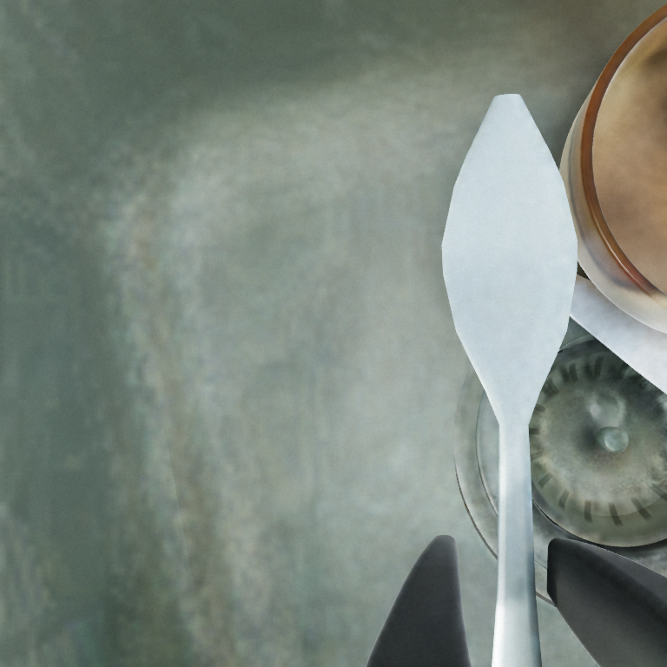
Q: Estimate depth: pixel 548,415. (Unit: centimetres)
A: Measured from the camera, pixel 548,415 is 28.6 centimetres away.
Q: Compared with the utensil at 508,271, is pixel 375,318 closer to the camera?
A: No.
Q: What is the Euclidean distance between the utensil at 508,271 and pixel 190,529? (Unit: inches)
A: Going straight from the utensil at 508,271 to pixel 190,529 covers 6.0 inches.
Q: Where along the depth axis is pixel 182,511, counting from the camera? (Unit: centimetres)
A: Pixel 182,511 sits 23.8 centimetres from the camera.
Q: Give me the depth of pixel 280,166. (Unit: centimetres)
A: From the viewpoint of this photo, pixel 280,166 is 26.2 centimetres away.
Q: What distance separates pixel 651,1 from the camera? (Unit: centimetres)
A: The camera is separated from pixel 651,1 by 24.2 centimetres.
